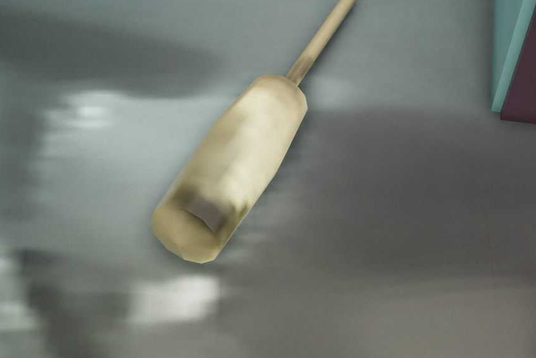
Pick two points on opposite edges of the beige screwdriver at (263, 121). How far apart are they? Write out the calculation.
Real span: about 1.8 cm
Edges: (233, 102), (292, 141)
Apparent span = sqrt((292 - 233)^2 + (141 - 102)^2) = 71 px
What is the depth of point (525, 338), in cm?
26.7
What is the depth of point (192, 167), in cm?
27.0
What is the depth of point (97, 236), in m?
0.283
